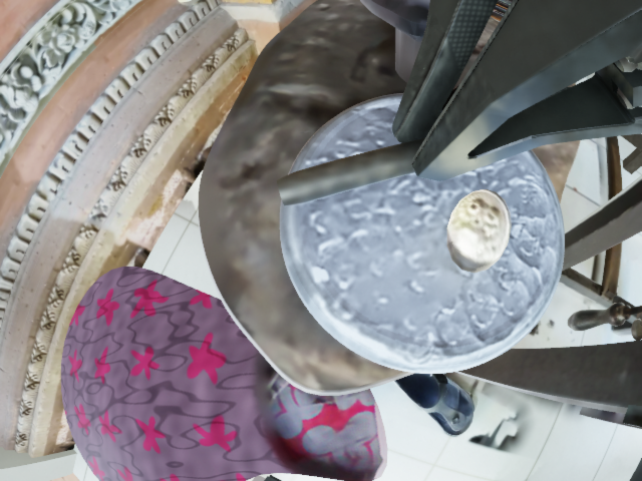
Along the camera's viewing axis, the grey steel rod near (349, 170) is 8.1 centimetres out.
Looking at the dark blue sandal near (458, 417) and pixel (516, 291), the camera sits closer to pixel (516, 291).
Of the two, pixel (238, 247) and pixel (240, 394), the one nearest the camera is pixel (238, 247).
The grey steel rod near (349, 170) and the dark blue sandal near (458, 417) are 70.4 centimetres apart.
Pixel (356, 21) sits 14.7 centimetres from the camera.
